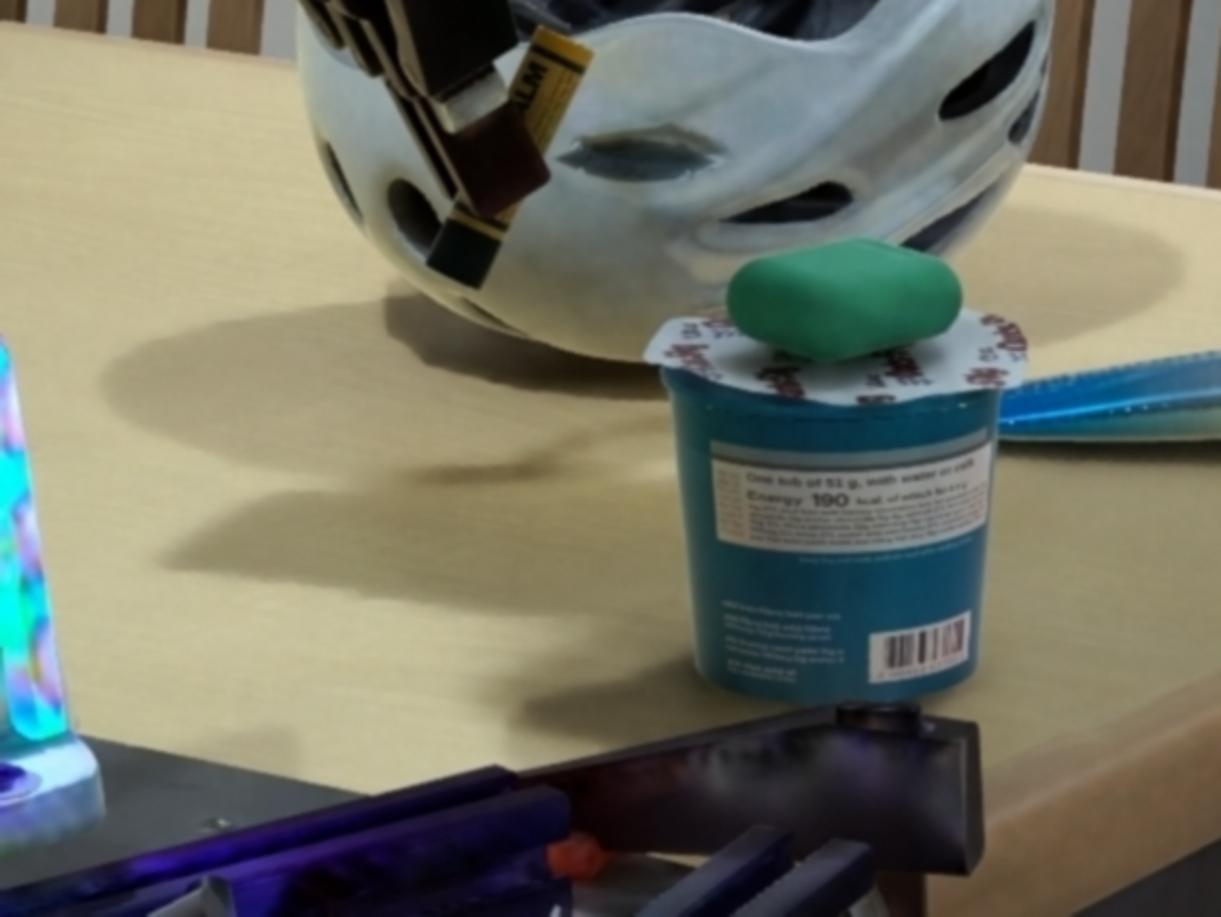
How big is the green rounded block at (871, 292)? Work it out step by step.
Physical size ~ 5.7 cm
Edges: (733, 323), (957, 274)
Size in the image = sqrt((957 - 733)**2 + (323 - 274)**2) = 229 px
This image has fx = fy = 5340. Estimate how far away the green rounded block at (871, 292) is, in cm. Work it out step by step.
Distance from the camera = focal length * physical size / size in the image = 5340 * 5.7 / 229 = 132.9 cm
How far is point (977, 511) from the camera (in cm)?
133.6
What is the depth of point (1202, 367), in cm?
156.1
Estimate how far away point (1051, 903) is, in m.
1.252
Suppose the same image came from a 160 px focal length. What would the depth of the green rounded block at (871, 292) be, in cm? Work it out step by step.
Distance from the camera = focal length * physical size / size in the image = 160 * 5.7 / 229 = 4.0 cm
